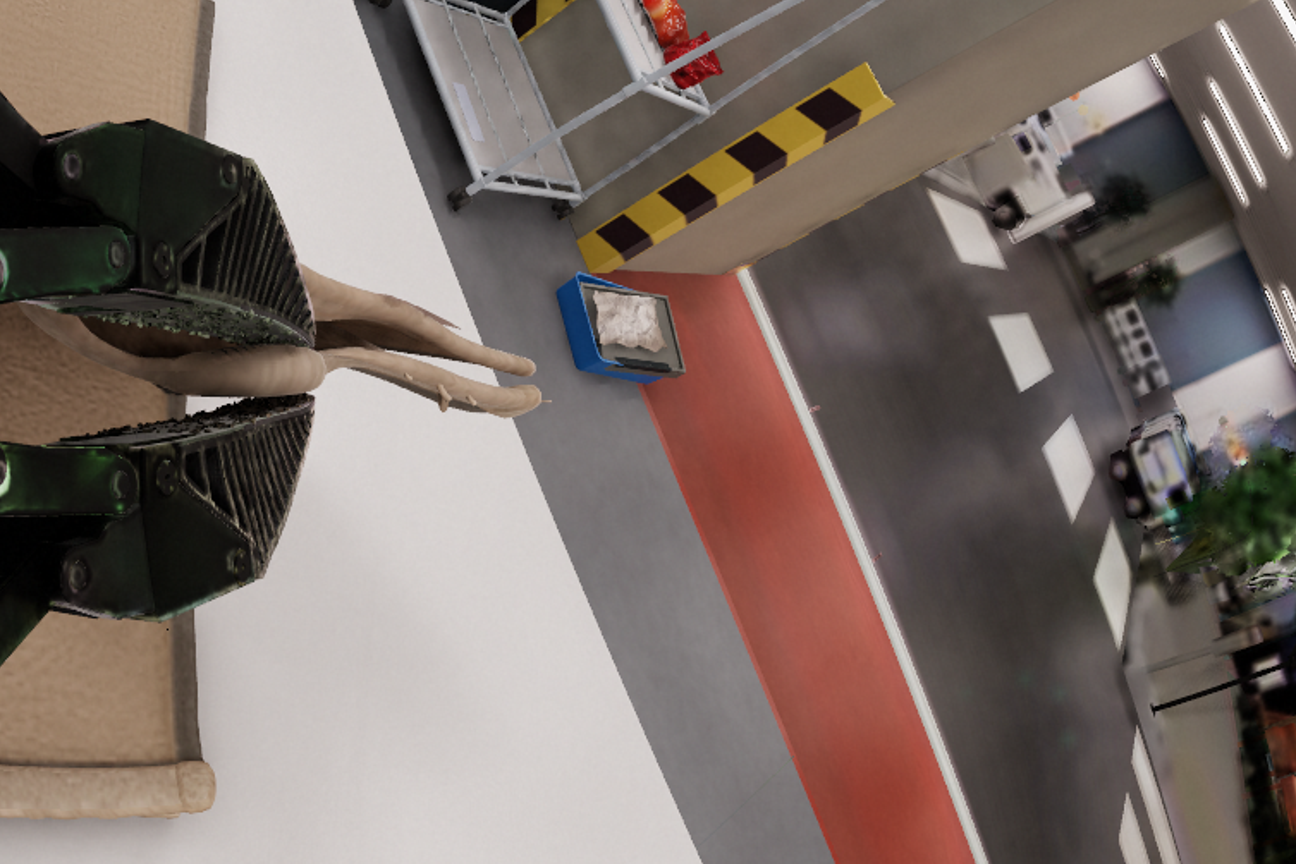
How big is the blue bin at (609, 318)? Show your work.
Physical span ~ 23.1 cm
Opposite edges: (608, 281), (633, 381)
Span in pixels = sqrt((633 - 608)**2 + (381 - 281)**2) = 103 px
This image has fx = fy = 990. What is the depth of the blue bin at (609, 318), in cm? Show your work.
Distance from the camera = focal length * physical span / span in pixels = 990 * 23.1 / 103 = 222.0 cm
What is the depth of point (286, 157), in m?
0.48
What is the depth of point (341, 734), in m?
0.38
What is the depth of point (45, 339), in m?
0.33
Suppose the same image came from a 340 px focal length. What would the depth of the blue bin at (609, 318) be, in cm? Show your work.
Distance from the camera = focal length * physical span / span in pixels = 340 * 23.1 / 103 = 76.3 cm
